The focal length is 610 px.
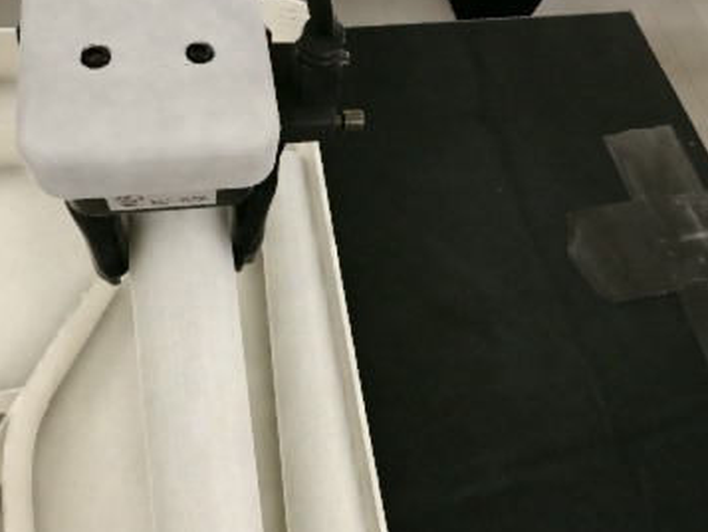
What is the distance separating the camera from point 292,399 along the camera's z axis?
10.40 inches

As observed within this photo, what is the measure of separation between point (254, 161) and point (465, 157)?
0.28m

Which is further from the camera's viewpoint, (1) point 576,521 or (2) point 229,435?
(1) point 576,521

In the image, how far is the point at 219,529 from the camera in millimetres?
190

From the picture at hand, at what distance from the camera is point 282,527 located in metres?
0.27

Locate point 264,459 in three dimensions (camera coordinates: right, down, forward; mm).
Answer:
(-41, 88, 282)

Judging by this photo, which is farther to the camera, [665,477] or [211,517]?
[665,477]

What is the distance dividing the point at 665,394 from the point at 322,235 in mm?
211

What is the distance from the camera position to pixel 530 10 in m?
1.46

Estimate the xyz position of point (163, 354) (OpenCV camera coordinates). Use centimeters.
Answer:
(-6.3, 2.9, 20.1)

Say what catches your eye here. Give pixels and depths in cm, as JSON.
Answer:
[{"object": "white table leg", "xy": [227, 499], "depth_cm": 19.4}]

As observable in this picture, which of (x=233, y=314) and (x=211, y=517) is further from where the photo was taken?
(x=233, y=314)

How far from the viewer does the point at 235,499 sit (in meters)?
0.20

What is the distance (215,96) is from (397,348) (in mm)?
223

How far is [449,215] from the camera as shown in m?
0.35

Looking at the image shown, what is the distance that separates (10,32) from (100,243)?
0.17 meters

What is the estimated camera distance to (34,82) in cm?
10.8

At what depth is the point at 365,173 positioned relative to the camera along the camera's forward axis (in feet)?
1.16
